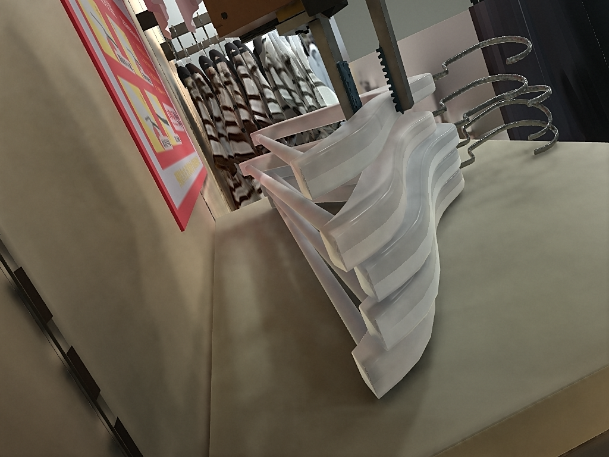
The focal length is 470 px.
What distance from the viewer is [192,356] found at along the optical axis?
247 mm

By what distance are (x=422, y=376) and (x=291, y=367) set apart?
0.07m

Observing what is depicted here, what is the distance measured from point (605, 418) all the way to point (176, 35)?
4.908 ft

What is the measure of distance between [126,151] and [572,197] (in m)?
0.29

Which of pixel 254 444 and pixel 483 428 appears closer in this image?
pixel 483 428

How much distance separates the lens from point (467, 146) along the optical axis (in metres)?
0.52

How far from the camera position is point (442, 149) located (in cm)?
34.7

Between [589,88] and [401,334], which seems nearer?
[401,334]

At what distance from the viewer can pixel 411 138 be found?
1.083ft

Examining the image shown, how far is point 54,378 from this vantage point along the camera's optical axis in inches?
4.57

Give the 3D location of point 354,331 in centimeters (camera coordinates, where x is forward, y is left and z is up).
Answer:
(21.3, -2.2, -4.6)

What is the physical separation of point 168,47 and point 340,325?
1707mm

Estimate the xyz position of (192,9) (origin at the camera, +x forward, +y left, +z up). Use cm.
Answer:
(91.8, 21.8, 42.6)

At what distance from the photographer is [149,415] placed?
6.33 inches

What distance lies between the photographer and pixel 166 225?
0.34 m

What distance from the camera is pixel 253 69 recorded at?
128.2 centimetres

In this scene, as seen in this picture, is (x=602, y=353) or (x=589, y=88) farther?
(x=589, y=88)
